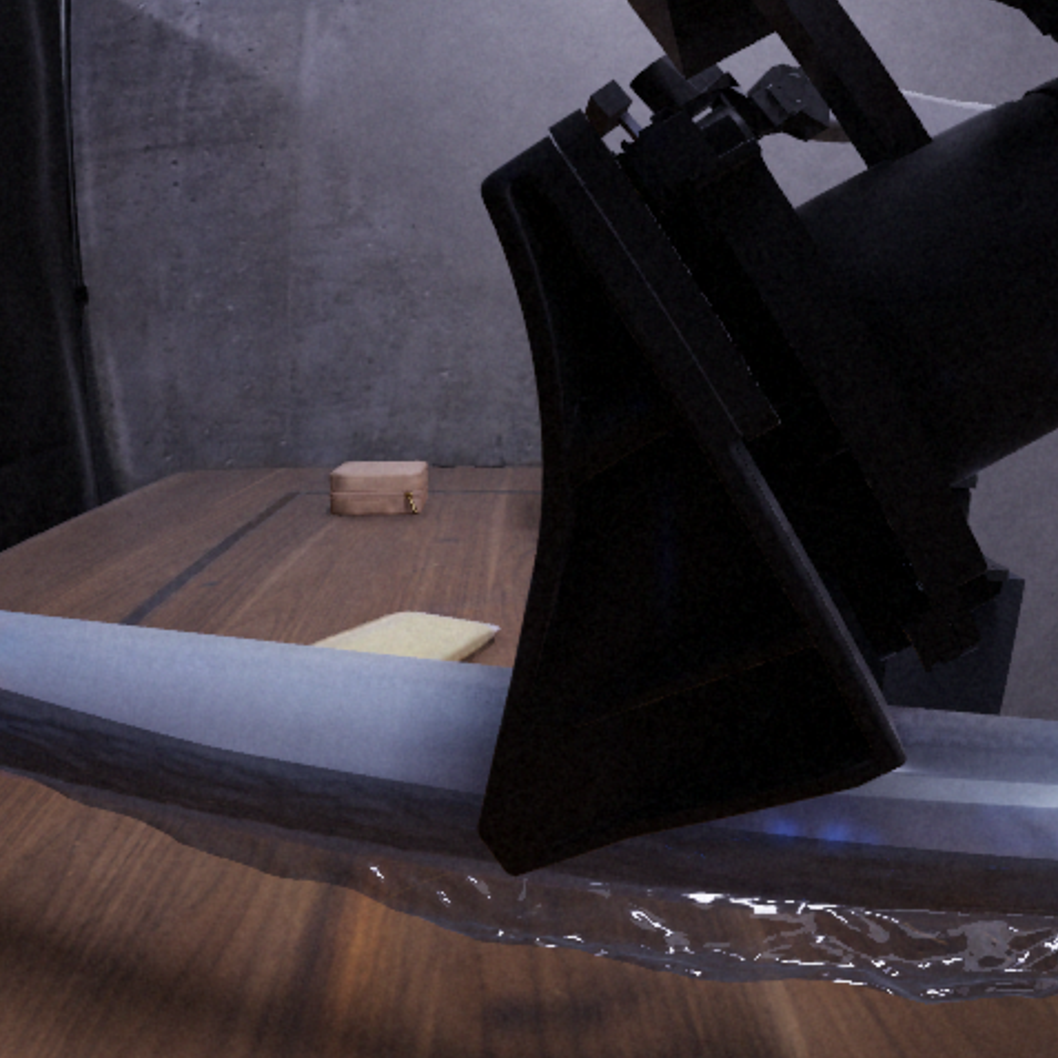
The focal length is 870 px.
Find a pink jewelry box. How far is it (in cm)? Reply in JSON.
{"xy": [362, 484], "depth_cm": 88.7}
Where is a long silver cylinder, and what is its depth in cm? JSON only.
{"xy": [302, 746], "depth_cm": 16.9}
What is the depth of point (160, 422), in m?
1.201
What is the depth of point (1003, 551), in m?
1.373
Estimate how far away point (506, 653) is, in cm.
52.3
